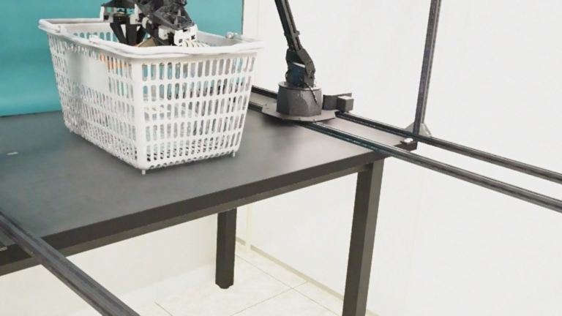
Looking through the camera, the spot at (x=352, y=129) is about 5.4 ft away.
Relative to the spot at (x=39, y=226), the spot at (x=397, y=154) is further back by 1.5 ft.
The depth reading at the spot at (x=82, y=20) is 4.7 ft.
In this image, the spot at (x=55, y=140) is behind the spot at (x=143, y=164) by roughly 0.6 ft.
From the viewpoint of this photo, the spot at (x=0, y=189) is 3.5 ft away.
